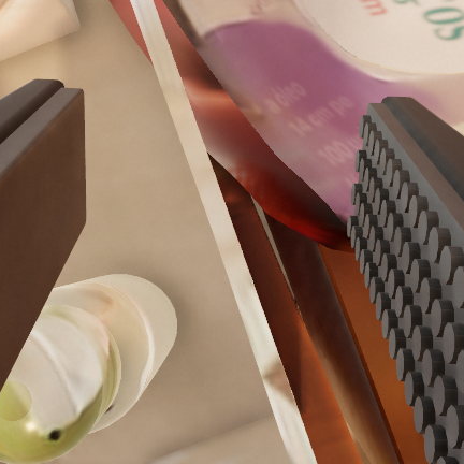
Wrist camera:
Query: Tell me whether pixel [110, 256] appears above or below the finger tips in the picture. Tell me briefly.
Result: Pixel [110, 256] appears below the finger tips in the picture.
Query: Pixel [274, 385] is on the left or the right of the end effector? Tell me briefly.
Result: Hmm, right.
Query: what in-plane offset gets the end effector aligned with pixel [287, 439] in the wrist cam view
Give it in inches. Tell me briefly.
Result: The move is 0.6 inches right and 2.6 inches down.
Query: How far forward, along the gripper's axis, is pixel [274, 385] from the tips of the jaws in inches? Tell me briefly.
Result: That'd be 1.3 inches.
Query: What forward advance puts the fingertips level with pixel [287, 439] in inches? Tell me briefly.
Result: Close to 1.0 inches.
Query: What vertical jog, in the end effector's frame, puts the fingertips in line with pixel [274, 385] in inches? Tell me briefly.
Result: Move 2.3 inches down.
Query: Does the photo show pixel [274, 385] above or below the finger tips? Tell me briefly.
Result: In the photo, pixel [274, 385] is below the finger tips.
